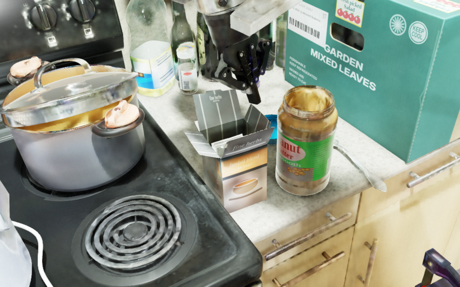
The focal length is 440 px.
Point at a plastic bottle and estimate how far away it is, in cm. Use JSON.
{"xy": [149, 23], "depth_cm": 99.0}
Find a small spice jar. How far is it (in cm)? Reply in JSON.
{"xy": [188, 82], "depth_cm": 108.2}
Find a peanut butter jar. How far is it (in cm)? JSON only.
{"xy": [311, 113], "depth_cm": 70.0}
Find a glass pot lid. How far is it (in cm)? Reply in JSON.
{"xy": [104, 87], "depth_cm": 65.3}
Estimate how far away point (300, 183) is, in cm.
78.1
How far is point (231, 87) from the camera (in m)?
0.721
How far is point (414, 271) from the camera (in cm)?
127.9
